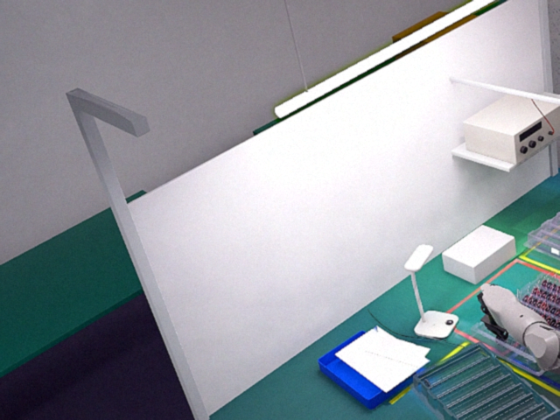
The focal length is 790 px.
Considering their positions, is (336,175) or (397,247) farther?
(397,247)

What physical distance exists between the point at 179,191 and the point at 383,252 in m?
1.002

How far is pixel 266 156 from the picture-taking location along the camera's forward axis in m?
2.663

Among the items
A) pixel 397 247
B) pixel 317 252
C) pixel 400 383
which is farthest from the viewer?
pixel 397 247

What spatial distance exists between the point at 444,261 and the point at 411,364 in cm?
60.5

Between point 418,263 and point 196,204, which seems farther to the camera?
point 418,263

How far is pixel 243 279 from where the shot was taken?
9.053 ft

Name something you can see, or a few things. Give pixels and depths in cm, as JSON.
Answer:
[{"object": "white papers", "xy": [379, 369], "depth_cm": 277.4}, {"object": "white box", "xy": [488, 253], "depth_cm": 313.5}]

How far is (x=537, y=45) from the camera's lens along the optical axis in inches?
131.76

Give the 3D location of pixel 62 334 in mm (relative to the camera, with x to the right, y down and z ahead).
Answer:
(-963, 552, 3505)

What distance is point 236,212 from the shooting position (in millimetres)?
2657

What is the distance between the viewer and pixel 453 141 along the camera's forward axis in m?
3.205

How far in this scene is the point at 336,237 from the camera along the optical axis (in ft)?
9.739

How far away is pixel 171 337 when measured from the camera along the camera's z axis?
8.618 ft

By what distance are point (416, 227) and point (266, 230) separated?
0.758m

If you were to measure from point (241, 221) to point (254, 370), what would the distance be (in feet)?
1.965

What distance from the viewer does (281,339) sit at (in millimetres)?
2951

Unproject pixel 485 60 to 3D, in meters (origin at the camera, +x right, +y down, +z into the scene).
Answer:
(0.824, -0.599, 3.178)
